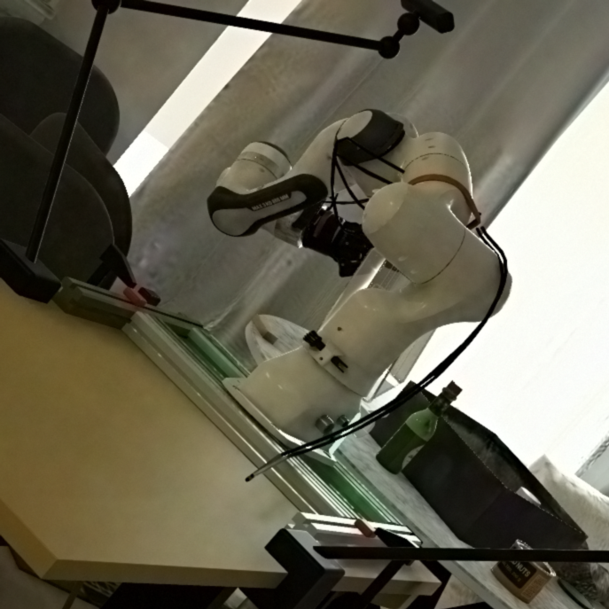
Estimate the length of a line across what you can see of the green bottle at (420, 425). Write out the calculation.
Physical span ≈ 16.8 cm
Edge pixels: (383, 467), (452, 391)
Span in pixels = √((452 − 383)² + (467 − 391)²) = 103 px
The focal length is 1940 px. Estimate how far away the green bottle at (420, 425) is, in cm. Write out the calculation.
Depth = focal length × physical span / span in pixels = 1940 × 16.8 / 103 = 316.4 cm
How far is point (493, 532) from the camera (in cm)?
316.2
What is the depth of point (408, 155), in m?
2.966
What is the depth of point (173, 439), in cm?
248.8
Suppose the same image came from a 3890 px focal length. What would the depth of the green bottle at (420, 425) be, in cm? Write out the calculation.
Depth = focal length × physical span / span in pixels = 3890 × 16.8 / 103 = 634.5 cm
